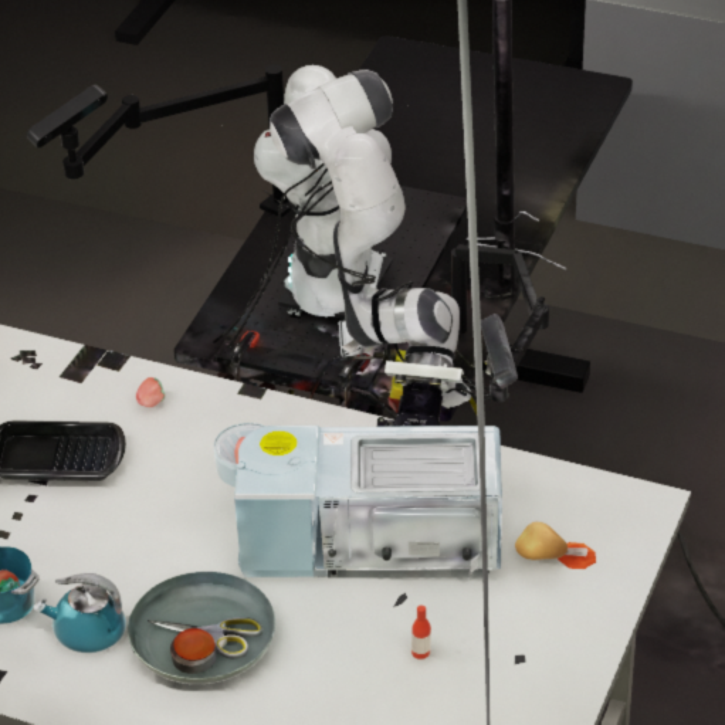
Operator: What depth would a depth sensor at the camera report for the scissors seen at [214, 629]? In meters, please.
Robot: The scissors seen at [214, 629] have a depth from the camera of 3.93 m.
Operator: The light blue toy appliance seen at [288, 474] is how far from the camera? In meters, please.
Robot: The scene depth at the light blue toy appliance seen at [288, 474] is 3.94 m.
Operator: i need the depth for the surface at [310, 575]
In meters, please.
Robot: Along the camera's viewing axis, the surface at [310, 575] is 4.04 m out.
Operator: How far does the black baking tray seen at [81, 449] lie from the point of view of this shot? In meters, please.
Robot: The black baking tray seen at [81, 449] lies at roughly 4.31 m from the camera.
